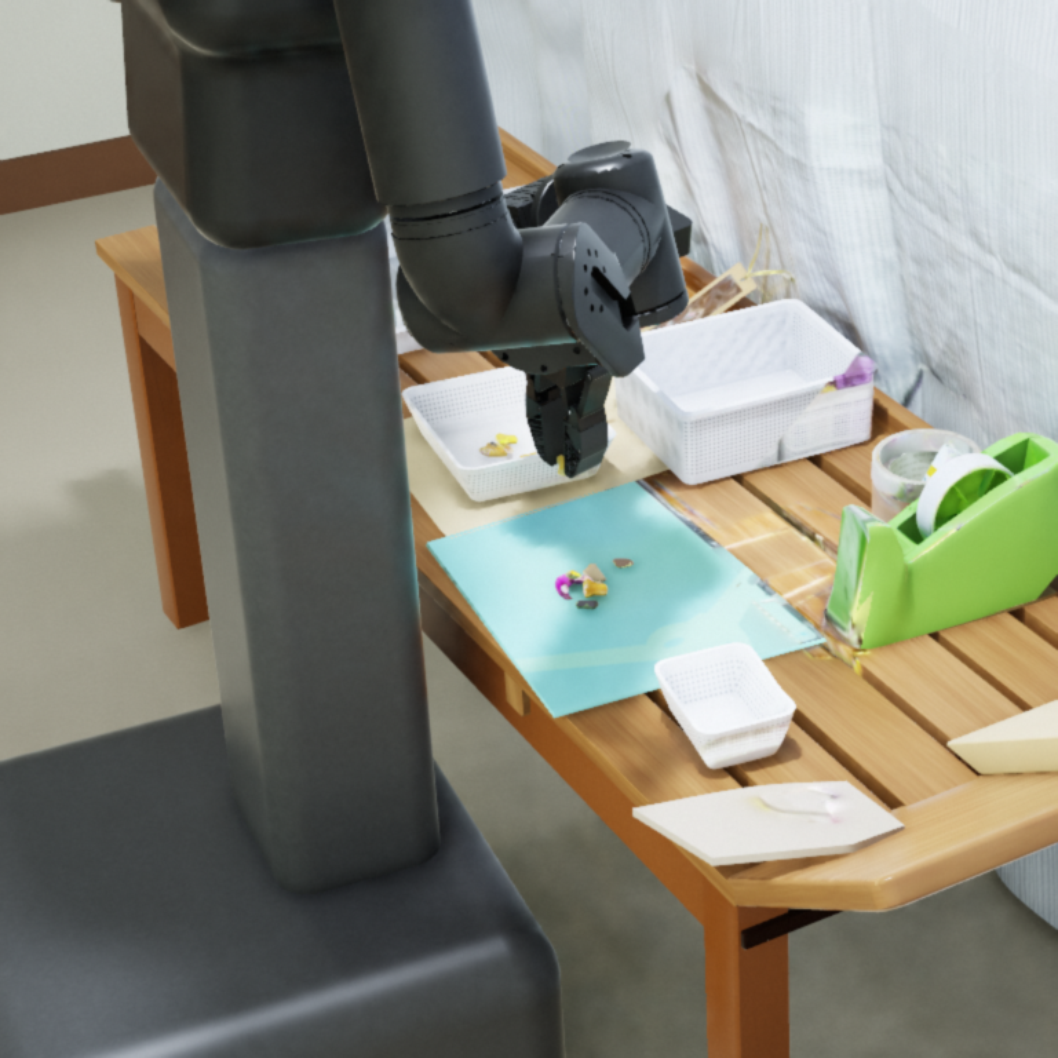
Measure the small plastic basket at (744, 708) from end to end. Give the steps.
Real size ≈ 7.9 cm
Endpoints: (683, 729), (769, 672)
Apparent size = √((769 − 683)² + (729 − 672)²) = 103 px
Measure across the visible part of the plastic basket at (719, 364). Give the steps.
Real size ≈ 22.4 cm
Endpoints: (622, 420), (870, 358)
Apparent size = √((870 − 622)² + (420 − 358)²) = 256 px
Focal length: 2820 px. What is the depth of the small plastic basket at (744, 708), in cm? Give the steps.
Depth = focal length × real size ÷ apparent size = 2820 × 7.9 ÷ 103 = 216.3 cm
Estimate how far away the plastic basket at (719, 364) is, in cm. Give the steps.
Depth = focal length × real size ÷ apparent size = 2820 × 22.4 ÷ 256 = 246.7 cm
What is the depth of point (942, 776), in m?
2.028
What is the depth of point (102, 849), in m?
2.329
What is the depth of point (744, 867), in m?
1.951
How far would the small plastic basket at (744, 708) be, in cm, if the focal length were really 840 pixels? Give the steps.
Depth = focal length × real size ÷ apparent size = 840 × 7.9 ÷ 103 = 64.4 cm
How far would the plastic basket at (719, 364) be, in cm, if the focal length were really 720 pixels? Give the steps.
Depth = focal length × real size ÷ apparent size = 720 × 22.4 ÷ 256 = 63.0 cm
